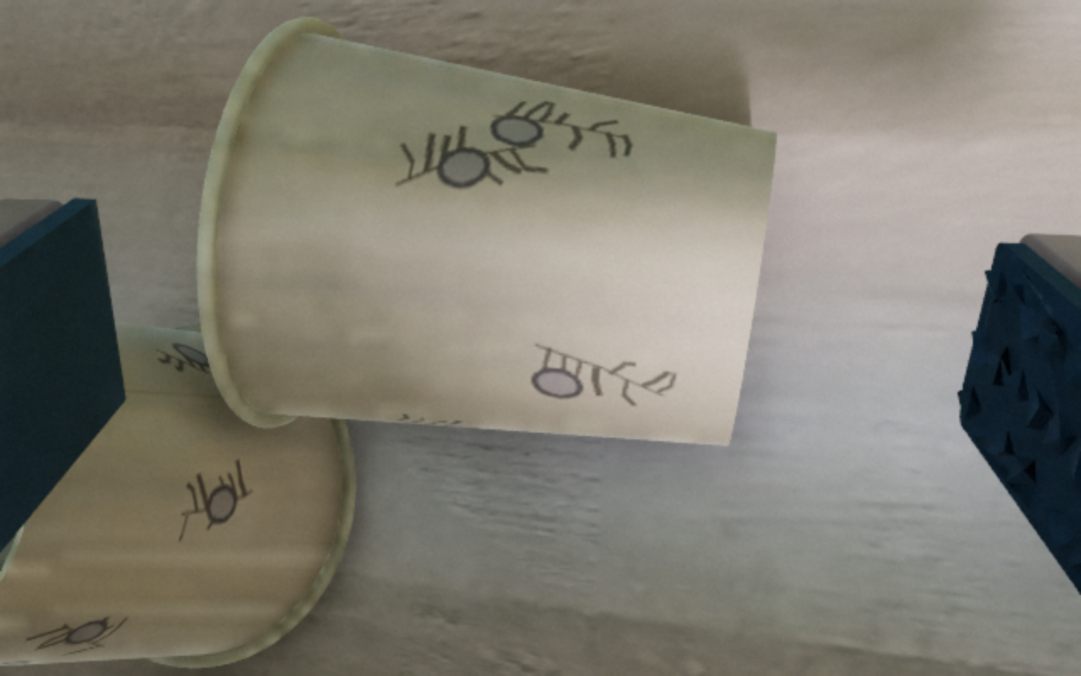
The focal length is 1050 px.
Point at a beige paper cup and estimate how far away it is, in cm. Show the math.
Position in the image: (326, 151)
Opposite edges: (201, 209), (756, 296)
Apparent size = √((756 − 201)² + (296 − 209)²) = 562 px
Real size ≈ 8.3 cm
Distance from the camera = focal length × real size / apparent size = 1050 × 8.3 / 562 = 15.5 cm
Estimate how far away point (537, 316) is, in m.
0.16
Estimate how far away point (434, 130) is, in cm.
15.9
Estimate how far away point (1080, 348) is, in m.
0.08
